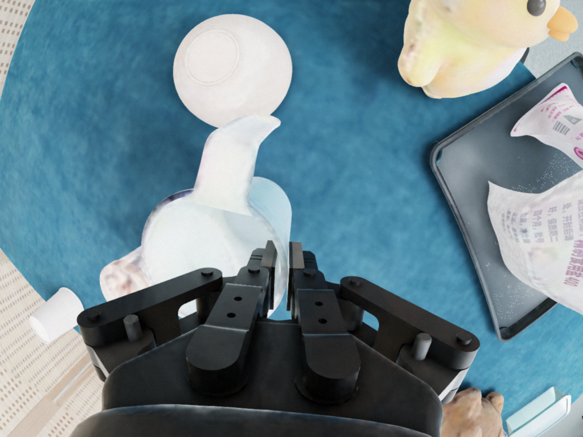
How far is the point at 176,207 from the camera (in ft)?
0.49

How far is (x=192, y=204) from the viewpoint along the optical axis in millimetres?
172

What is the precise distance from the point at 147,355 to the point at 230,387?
2.5 centimetres

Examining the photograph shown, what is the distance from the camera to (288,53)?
0.24 m

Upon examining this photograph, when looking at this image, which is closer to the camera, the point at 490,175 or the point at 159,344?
the point at 159,344

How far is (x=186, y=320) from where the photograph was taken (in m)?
0.11

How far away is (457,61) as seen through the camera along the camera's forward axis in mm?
151

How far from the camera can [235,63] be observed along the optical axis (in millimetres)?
196

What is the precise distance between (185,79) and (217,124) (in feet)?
0.18

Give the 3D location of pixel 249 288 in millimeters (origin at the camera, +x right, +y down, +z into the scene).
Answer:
(-14, 23, 90)

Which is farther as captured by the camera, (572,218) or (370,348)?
(572,218)

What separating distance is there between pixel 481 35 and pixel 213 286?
191 mm

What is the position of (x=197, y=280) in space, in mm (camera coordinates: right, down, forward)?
(-35, 23, 101)

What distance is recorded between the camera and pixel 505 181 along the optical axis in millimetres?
246

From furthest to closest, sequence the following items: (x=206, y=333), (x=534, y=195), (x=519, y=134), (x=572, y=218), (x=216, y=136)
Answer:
(x=519, y=134)
(x=534, y=195)
(x=572, y=218)
(x=216, y=136)
(x=206, y=333)

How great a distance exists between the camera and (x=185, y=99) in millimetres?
222

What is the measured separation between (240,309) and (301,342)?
0.065 feet
